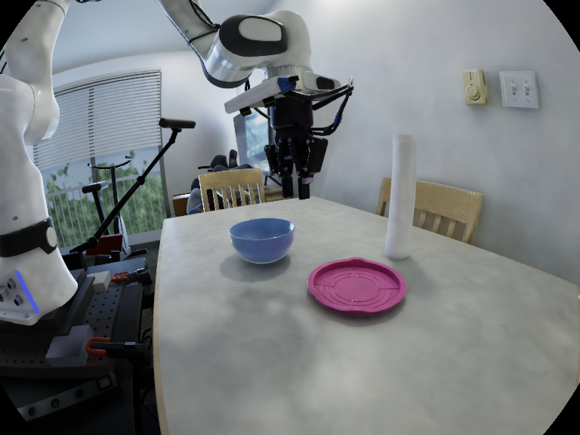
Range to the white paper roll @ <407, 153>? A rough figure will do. 42 centimetres
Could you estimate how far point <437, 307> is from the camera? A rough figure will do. 30 centimetres
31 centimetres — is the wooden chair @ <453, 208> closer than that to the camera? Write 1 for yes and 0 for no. 0
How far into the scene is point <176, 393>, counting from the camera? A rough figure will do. 18 centimetres
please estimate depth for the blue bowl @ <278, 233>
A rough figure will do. 58 centimetres
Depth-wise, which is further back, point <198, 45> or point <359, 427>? point <198, 45>
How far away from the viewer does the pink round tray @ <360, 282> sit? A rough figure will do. 41 centimetres
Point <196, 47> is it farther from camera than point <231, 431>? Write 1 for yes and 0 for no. 1
